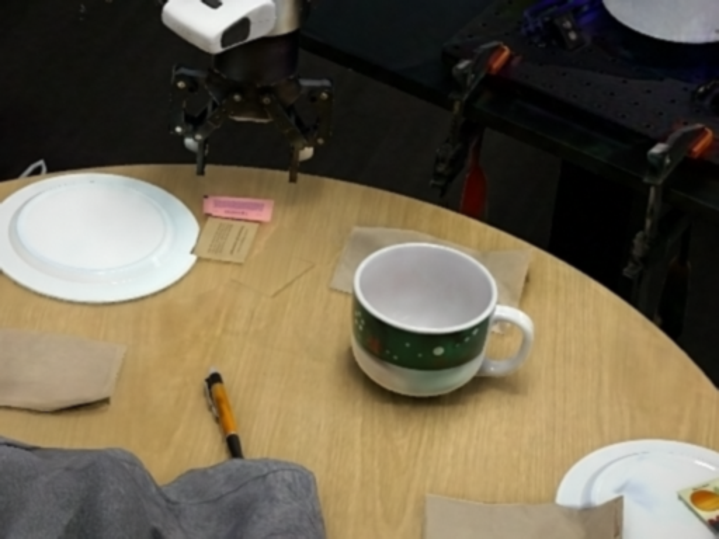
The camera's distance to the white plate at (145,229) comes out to 2.5 m.
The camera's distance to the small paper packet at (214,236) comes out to 2.5 m.
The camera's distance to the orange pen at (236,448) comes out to 2.2 m.
